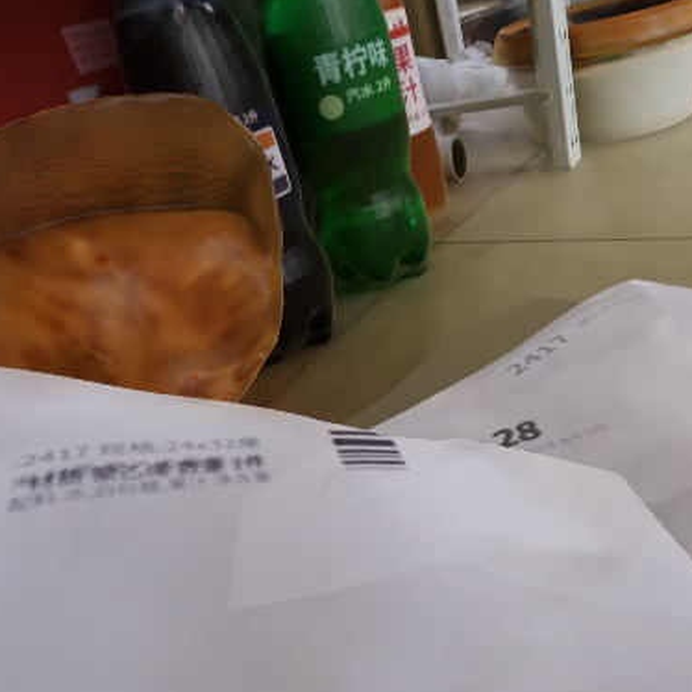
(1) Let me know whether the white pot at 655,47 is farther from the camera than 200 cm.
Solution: Nope
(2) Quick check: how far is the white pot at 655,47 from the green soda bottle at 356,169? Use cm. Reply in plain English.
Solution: The white pot at 655,47 and the green soda bottle at 356,169 sit about 45.9 cm from each other.
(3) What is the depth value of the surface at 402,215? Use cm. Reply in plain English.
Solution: From the lens, the surface at 402,215 is about 59.7 cm away.
